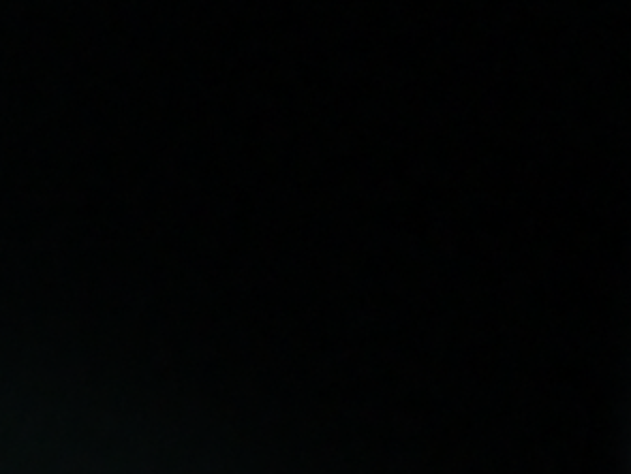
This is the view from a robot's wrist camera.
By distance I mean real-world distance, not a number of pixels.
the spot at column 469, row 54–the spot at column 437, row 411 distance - 1.6 cm
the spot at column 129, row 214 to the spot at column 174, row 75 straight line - 0.7 cm
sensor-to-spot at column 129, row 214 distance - 6.9 cm
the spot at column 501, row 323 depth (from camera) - 6.1 cm
